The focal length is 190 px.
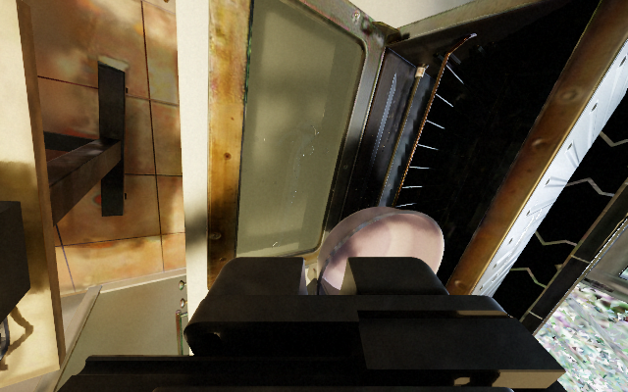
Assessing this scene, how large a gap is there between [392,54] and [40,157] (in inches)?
20.56

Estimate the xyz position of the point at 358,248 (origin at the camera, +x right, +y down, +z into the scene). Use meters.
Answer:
(0.043, 0.051, 0.181)

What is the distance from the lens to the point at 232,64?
0.16 metres

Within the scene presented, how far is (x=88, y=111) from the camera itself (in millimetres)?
765

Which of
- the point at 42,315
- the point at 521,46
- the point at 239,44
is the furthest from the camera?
the point at 42,315

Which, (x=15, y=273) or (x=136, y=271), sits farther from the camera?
(x=136, y=271)

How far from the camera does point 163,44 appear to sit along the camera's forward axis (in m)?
0.81

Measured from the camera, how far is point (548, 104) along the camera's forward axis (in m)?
0.13

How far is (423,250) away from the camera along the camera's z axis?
175 mm

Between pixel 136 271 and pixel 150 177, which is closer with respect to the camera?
pixel 150 177

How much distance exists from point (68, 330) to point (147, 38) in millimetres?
1283

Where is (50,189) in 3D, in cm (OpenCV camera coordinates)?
(-47.5, -1.2, 33.6)

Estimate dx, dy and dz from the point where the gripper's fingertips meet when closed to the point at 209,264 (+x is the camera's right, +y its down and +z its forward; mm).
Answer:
(-129, 13, 75)

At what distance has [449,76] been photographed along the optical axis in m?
0.29

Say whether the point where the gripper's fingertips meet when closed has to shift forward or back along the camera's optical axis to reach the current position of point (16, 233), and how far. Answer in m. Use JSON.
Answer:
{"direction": "forward", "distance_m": 0.091}

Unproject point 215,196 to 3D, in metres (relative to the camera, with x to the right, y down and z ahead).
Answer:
(-0.105, 0.001, 0.198)

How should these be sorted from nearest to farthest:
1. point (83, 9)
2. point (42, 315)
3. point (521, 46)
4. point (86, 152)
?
point (521, 46) < point (42, 315) < point (86, 152) < point (83, 9)

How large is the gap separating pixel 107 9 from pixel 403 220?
1.24 metres

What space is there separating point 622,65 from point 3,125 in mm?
620

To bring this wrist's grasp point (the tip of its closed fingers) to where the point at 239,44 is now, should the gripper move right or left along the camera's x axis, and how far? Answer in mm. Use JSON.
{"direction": "left", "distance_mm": 67}

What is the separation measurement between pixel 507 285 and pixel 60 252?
5.645ft

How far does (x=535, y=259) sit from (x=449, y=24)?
537 mm

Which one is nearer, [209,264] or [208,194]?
[208,194]

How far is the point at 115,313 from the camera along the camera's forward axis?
90.6cm

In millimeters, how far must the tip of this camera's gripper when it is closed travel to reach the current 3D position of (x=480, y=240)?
146

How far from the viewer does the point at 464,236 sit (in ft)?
1.32

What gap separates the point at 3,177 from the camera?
0.25 meters
